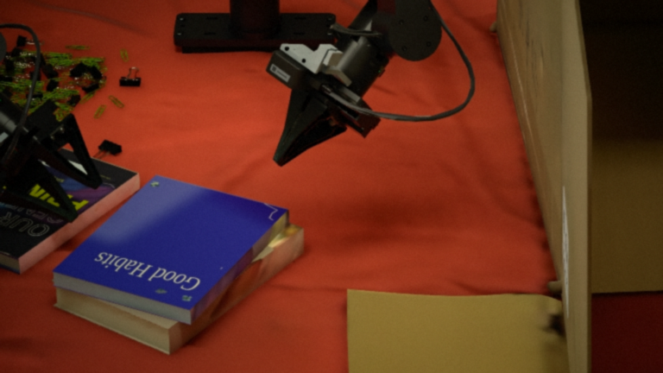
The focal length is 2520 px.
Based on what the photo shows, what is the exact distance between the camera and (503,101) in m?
3.002

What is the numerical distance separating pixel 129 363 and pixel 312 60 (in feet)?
1.176

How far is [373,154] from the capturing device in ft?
9.513

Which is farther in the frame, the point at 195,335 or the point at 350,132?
the point at 350,132

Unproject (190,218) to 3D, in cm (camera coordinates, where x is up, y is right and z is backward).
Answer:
(-3.4, -15.0, -268.7)

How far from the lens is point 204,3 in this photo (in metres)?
3.223

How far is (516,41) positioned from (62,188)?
583 millimetres

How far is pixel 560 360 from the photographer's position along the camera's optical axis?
2.536 metres

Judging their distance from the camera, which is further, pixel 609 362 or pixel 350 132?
pixel 350 132

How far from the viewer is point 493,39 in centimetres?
313.5

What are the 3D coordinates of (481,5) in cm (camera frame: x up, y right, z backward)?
(23.0, 19.1, -321.3)

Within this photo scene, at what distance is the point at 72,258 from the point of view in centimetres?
262.2

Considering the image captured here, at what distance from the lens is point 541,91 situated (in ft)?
8.996

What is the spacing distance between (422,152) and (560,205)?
12.21 inches

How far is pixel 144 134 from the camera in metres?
2.942

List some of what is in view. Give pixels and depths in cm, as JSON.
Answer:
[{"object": "black binder clip", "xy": [106, 144], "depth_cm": 290.7}, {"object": "thick book", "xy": [86, 307], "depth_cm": 261.1}]

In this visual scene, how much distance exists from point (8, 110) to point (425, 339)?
50.6 centimetres

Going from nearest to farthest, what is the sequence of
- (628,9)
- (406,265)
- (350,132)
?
(406,265) < (350,132) < (628,9)
